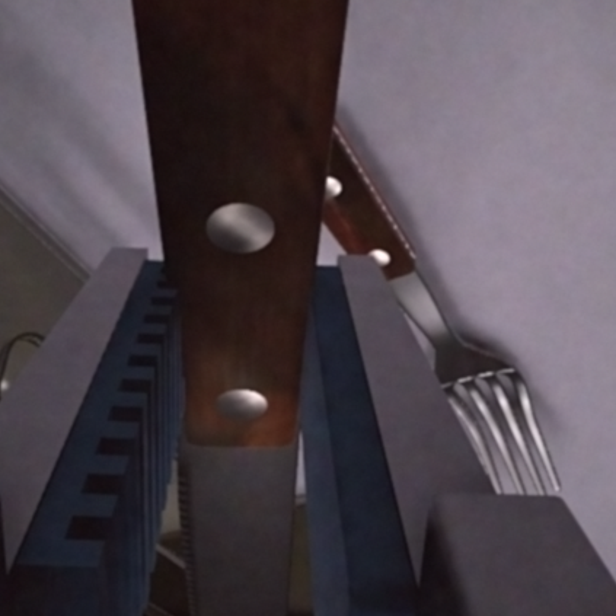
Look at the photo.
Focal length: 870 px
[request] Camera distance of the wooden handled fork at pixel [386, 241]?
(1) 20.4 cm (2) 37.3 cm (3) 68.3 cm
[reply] 1
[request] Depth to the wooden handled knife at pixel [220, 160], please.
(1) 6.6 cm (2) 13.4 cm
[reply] 1
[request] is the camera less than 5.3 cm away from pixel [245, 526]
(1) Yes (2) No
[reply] 2
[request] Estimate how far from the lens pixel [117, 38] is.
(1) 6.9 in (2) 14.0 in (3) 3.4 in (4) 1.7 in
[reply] 1
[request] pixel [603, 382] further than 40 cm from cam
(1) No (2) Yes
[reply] 1
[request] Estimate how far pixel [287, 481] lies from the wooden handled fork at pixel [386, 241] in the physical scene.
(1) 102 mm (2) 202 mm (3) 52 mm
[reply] 1
